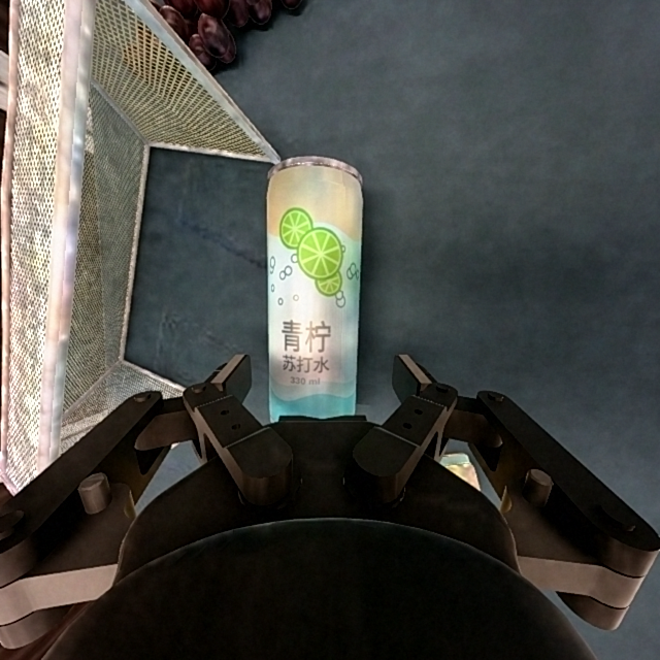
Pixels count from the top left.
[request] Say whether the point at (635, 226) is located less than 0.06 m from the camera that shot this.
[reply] no
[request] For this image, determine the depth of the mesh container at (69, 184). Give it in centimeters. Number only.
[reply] 7.6
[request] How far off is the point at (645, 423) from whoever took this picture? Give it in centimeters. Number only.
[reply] 14.9
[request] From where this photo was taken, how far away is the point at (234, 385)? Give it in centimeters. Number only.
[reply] 11.9
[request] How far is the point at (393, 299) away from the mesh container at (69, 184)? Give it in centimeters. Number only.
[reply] 15.8
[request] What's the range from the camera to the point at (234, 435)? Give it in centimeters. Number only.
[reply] 6.7
